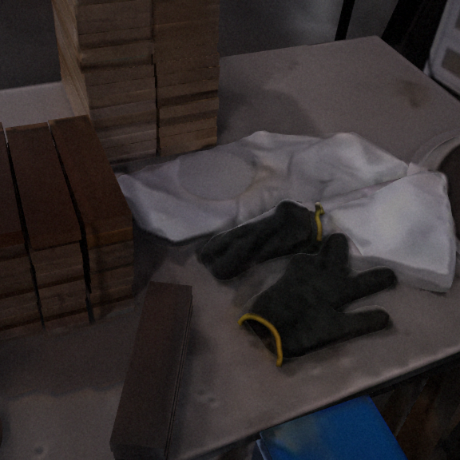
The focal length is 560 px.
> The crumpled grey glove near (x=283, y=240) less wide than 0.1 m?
Yes
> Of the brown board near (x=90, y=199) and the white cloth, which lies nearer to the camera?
brown board
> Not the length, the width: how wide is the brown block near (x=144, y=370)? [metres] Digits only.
0.046
